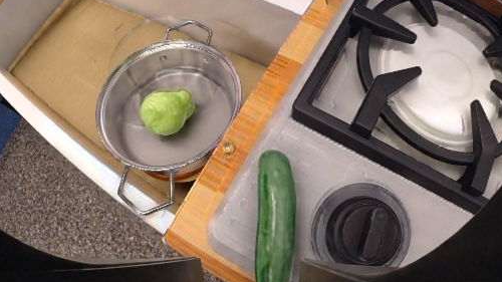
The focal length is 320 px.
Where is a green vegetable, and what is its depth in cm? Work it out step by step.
Pixel: (168, 117)
Edge pixels: (166, 90), (168, 134)
Apparent span = √((168 − 166)² + (134 − 90)²) = 44 px
Real span ≈ 2.8 cm
Distance = focal length × real span / apparent span = 320 × 2.8 / 44 = 20.4 cm
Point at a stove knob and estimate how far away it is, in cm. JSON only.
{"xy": [359, 218], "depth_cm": 12.9}
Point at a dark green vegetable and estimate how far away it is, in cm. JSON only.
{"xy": [279, 198], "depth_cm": 13.0}
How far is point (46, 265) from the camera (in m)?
0.03
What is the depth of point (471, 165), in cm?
13.6
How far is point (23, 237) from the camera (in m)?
0.65
